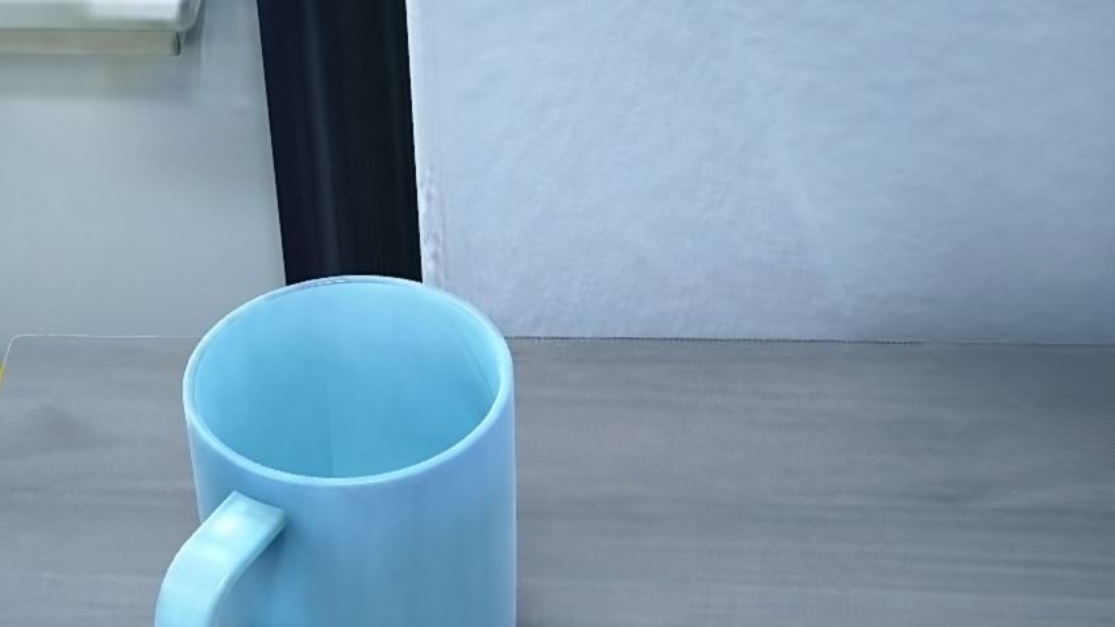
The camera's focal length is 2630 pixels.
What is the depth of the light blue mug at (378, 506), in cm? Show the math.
True size ≈ 9.1 cm
Edge pixels: (198, 506), (516, 506)
Apparent size = 516 - 198 = 318 px
Depth = focal length × true size / apparent size = 2630 × 9.1 / 318 = 75.3 cm
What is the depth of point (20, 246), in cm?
124.7
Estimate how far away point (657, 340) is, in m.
0.931
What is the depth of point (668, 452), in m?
0.886
